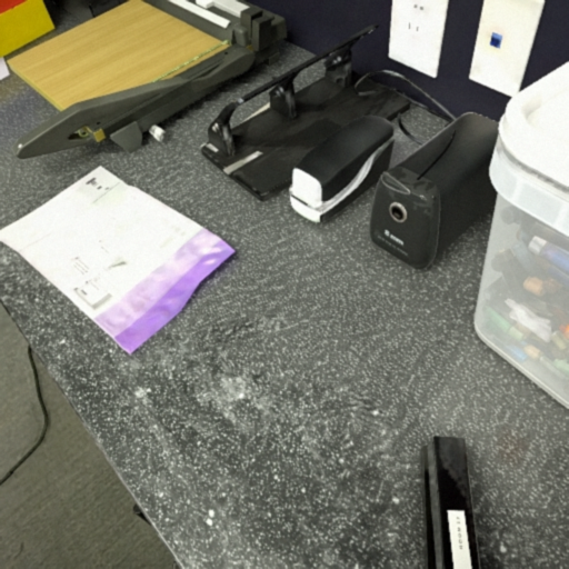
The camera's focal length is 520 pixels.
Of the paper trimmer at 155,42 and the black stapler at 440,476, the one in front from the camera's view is the black stapler.
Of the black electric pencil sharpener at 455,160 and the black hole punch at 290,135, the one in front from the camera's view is the black electric pencil sharpener.
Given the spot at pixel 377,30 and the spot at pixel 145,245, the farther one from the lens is the spot at pixel 377,30.
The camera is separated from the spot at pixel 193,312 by 57.6 centimetres.
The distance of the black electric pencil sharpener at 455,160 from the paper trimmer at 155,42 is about 56.5 centimetres.
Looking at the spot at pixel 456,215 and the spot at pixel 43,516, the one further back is the spot at pixel 43,516.
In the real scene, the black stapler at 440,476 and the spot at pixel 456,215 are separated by 28.0 centimetres, point to point.
